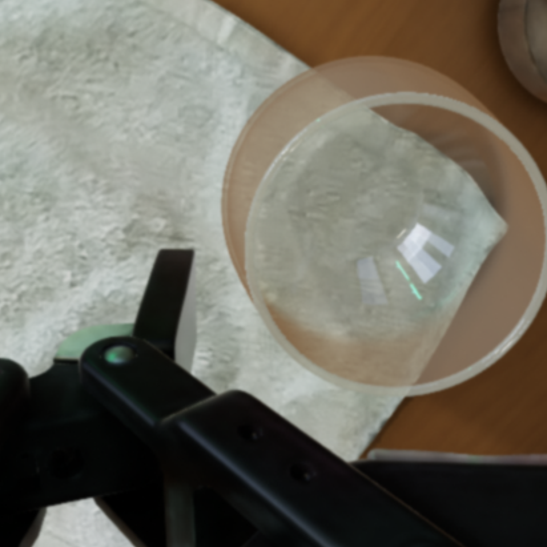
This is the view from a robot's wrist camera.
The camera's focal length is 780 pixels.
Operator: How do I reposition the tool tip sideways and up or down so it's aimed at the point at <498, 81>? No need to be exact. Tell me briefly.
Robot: Move the gripper 5 centimetres right and 1 centimetre up.
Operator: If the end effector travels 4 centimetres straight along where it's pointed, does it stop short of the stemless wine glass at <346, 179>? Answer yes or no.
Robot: yes
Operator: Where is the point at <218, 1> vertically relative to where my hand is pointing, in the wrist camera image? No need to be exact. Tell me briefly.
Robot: That's 4 centimetres up, gripper frame.
